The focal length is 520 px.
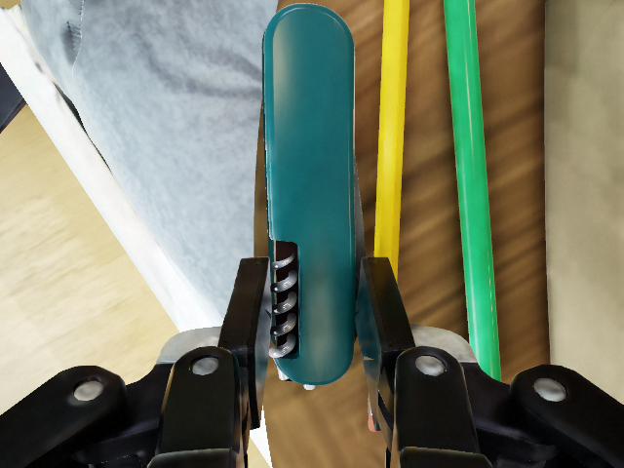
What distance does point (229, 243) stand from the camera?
63.6 centimetres

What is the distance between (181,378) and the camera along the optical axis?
85 mm

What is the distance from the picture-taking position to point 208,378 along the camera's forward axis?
0.086 m

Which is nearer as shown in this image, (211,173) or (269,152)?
(269,152)

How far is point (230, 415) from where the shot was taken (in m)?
0.078

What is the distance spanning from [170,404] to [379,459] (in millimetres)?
107

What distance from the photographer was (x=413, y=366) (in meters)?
0.088

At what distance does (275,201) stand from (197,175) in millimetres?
524

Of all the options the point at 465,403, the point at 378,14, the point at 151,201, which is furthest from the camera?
the point at 151,201

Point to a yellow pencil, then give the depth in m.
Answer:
(387,102), 0.148 m

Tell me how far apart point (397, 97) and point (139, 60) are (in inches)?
20.70

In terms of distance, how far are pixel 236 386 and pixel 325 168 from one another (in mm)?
57

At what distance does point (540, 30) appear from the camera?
156 millimetres

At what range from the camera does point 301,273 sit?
0.411 ft

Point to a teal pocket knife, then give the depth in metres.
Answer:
[318, 157], 0.121 metres

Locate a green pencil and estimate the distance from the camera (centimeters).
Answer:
[464, 131], 15.0 centimeters

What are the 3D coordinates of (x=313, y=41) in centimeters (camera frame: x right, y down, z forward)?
(0.0, -4.3, 11.6)

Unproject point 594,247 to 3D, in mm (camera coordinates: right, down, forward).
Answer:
(73, 3, 135)

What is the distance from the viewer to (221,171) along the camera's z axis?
62.5 cm
